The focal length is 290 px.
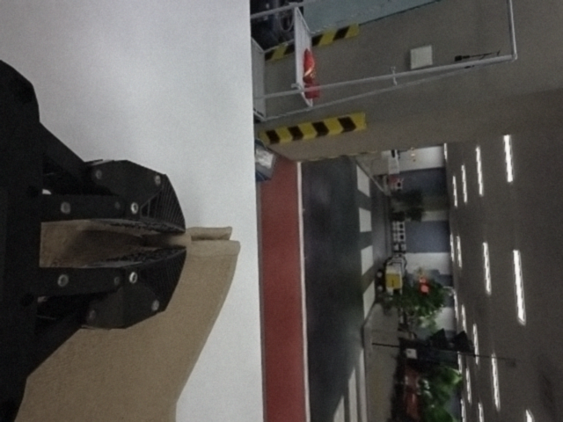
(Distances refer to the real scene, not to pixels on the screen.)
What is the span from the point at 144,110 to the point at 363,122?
181.5 cm

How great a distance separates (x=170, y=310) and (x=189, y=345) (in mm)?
68

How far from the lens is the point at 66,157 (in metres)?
0.10

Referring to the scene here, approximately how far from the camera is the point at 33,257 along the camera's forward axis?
0.222 feet

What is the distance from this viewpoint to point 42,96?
23.1cm

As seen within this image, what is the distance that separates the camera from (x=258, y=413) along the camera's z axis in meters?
0.49

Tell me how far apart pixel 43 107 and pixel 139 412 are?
0.27 metres

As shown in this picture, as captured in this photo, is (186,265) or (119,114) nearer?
(186,265)

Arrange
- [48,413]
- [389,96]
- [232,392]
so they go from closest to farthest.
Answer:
[48,413]
[232,392]
[389,96]

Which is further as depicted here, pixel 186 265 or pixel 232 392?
pixel 232 392

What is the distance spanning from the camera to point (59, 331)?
0.311ft

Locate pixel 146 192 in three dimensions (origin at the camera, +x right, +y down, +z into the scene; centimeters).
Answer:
(-6.4, -0.9, 14.0)

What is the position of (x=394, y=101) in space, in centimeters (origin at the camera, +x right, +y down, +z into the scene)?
(71.9, -69.6, 187.0)

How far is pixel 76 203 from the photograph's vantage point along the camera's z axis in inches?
3.83

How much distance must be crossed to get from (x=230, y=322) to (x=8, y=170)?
41.4 cm

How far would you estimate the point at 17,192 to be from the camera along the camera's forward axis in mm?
65

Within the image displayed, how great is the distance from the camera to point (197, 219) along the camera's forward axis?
0.39 meters
